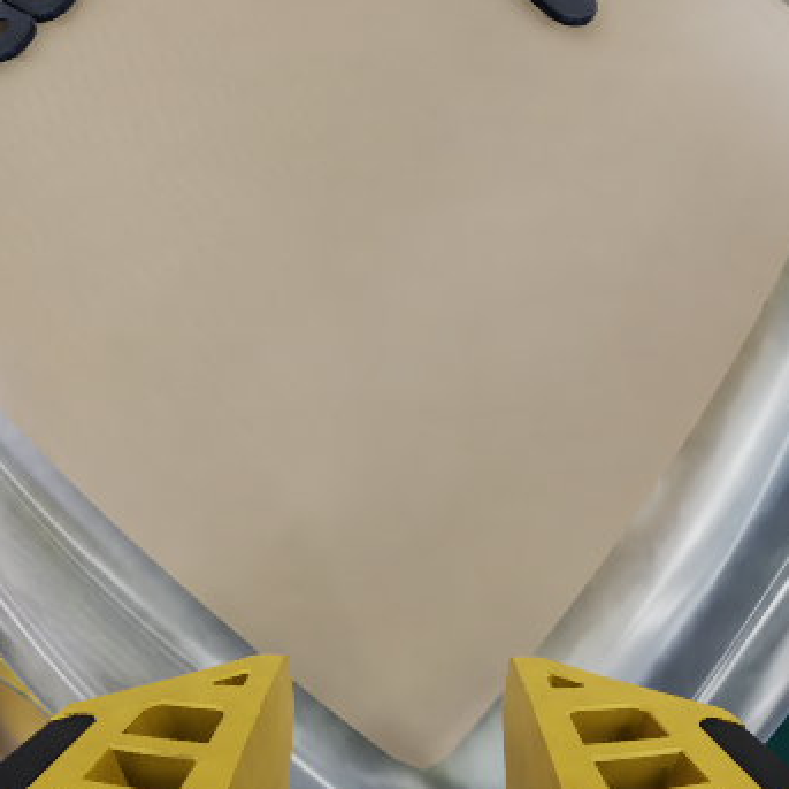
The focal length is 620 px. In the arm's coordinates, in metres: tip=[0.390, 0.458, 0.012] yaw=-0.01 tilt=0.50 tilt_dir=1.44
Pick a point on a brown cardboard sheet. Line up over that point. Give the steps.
Brown cardboard sheet: at (205, 198)
Spot straight below the gripper: (385, 610)
Error right in the image ≈ -0.050 m
Error up in the image ≈ 0.107 m
Image right, in the arm's axes = (cos(yaw), sin(yaw)) = (cos(-0.01), sin(-0.01)) = (1.000, -0.010)
Image up, in the arm's axes = (-sin(yaw), cos(yaw)) = (0.010, 1.000)
Move = error right × image right + error up × image up = -0.050 × (1.000, -0.010) + 0.107 × (0.010, 1.000) = (-0.049, 0.107) m
Target = tip + move = (0.390, 0.458) + (-0.049, 0.107) = (0.341, 0.565) m
Length of the move = √((-0.049)² + 0.107²) = 0.118 m
Lined up already (within 0.02 m)? 0.118 ≥ 0.02, so no
